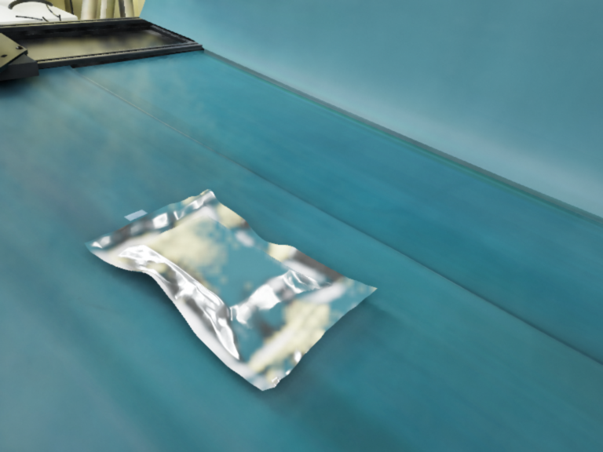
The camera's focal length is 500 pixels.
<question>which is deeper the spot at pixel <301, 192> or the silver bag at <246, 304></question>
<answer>The spot at pixel <301, 192> sits farther back.</answer>
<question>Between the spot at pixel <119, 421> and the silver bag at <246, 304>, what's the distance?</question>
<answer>103 millimeters</answer>
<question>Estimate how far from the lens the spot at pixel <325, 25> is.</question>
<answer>It's roughly 696 millimeters from the lens.</answer>
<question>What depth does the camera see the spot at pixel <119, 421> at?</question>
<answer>It's 262 millimeters away.</answer>
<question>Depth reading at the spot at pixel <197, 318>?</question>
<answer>I'd estimate 320 millimeters.</answer>
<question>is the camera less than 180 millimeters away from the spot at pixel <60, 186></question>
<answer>no</answer>
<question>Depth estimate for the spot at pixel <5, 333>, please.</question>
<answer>Close to 299 millimeters.</answer>
